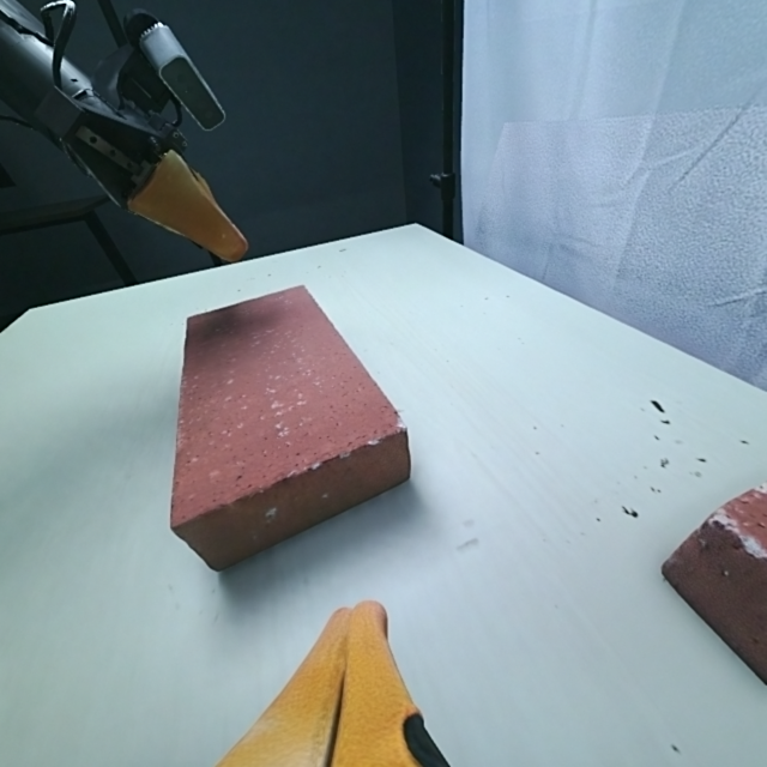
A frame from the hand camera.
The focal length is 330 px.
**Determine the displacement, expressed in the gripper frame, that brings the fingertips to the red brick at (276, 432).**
5.2 cm to the left, 4.4 cm up and 9.3 cm forward

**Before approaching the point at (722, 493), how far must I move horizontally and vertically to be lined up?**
18.9 cm to the right and 1.2 cm up

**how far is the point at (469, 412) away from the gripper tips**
approximately 17.8 cm

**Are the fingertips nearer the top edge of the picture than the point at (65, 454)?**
no

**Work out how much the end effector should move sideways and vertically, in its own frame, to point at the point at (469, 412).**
7.1 cm to the right and 5.1 cm up

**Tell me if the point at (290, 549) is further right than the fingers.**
no

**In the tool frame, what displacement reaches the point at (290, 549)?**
4.4 cm to the left, 2.0 cm down and 9.3 cm forward

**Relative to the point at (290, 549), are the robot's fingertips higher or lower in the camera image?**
lower

